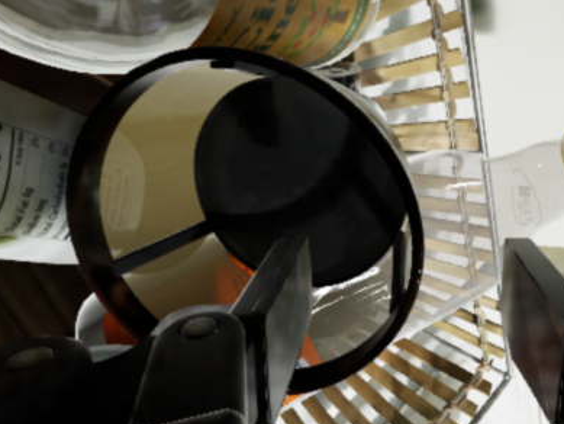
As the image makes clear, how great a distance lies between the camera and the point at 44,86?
4.91 inches

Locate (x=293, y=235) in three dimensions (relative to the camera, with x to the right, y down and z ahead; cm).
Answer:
(0.6, 0.8, 16.3)

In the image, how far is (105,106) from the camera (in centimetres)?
11.5

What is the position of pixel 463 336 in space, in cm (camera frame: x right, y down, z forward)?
(12.1, 8.2, 28.0)

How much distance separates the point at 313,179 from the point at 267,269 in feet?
0.218

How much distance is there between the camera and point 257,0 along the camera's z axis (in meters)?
0.110

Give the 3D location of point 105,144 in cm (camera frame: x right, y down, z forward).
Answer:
(-4.3, -1.8, 12.7)

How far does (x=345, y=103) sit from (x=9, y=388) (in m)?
0.068

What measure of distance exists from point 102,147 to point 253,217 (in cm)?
5.6

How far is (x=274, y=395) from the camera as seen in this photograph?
3.17 inches

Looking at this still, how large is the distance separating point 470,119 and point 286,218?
4.27 inches

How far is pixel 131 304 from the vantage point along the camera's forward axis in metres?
0.140

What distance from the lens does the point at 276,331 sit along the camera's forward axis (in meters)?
0.080

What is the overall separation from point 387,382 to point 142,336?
0.621 ft

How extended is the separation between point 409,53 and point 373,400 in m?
0.230

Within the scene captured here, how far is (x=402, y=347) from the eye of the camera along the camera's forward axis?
0.290 metres

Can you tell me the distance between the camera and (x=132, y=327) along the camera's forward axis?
0.137m

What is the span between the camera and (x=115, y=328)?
7.14 inches
